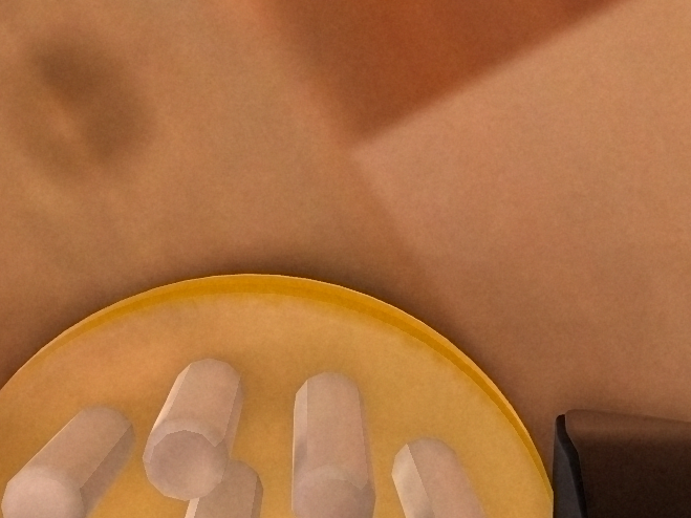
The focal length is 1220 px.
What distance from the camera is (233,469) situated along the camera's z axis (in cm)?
7.3

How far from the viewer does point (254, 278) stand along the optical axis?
75 millimetres

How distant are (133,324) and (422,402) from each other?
0.02 meters

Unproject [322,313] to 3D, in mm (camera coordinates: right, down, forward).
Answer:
(-1, 3, 73)

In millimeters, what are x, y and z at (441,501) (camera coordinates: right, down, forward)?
(5, 13, 65)

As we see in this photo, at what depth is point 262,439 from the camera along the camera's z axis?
0.245 feet

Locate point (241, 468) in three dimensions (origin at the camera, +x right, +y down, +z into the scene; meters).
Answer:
(-0.006, 0.013, 0.073)

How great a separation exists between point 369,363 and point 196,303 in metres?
0.01

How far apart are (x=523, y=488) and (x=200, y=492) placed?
24 mm

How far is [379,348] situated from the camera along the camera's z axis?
0.07 meters

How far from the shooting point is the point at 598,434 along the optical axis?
0.230ft

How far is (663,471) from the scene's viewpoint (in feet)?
0.21

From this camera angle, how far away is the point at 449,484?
0.221 feet

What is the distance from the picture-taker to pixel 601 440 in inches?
2.69

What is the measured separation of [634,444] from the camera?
0.07 meters
